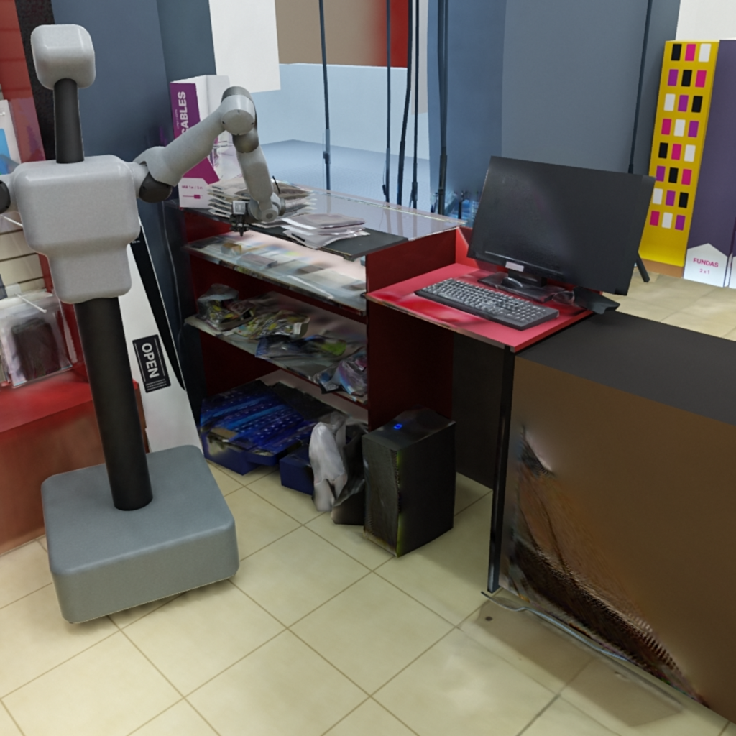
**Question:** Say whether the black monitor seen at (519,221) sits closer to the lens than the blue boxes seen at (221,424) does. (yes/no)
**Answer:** Yes.

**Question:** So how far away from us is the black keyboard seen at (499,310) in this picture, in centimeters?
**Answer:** 229cm or so.

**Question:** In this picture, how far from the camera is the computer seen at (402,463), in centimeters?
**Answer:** Approximately 252cm.

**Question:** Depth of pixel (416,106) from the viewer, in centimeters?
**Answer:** The depth is 392cm.

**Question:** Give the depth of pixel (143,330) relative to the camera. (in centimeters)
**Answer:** Its depth is about 298cm.

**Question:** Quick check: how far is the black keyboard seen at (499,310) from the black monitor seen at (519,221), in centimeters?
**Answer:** Roughly 37cm.

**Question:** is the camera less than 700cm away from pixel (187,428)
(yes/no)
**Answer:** Yes.

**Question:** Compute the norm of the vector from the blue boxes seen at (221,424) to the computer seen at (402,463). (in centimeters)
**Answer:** 107cm or so.

